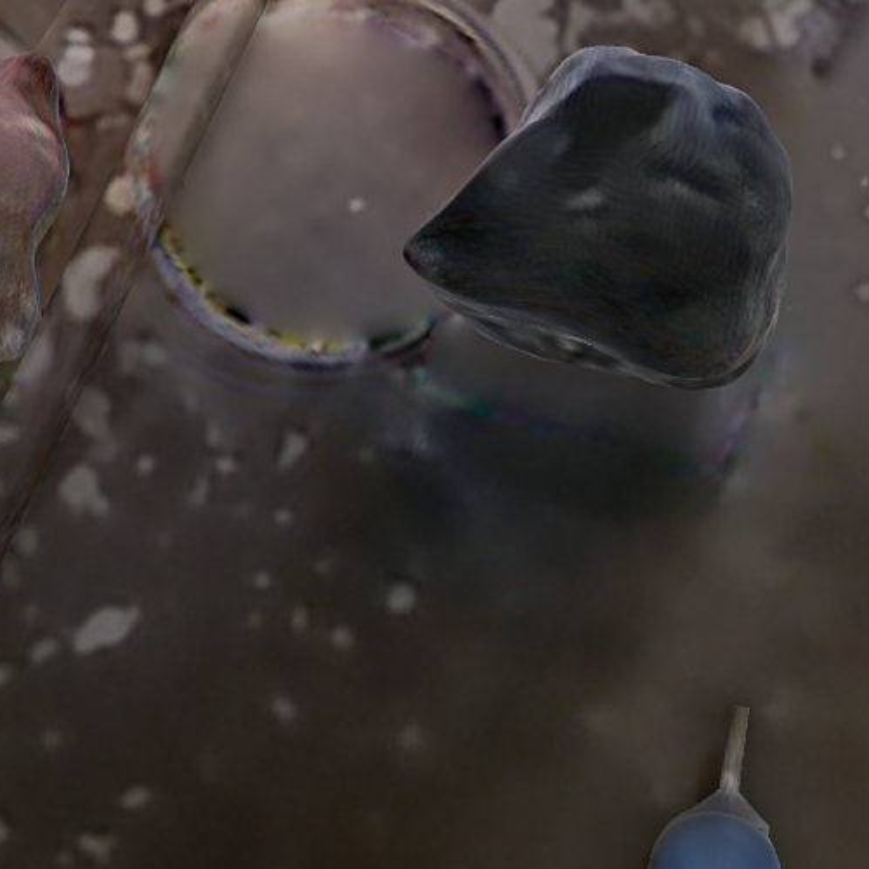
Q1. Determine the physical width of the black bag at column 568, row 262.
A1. 136 millimetres

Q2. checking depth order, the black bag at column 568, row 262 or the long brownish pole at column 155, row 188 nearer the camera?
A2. the black bag

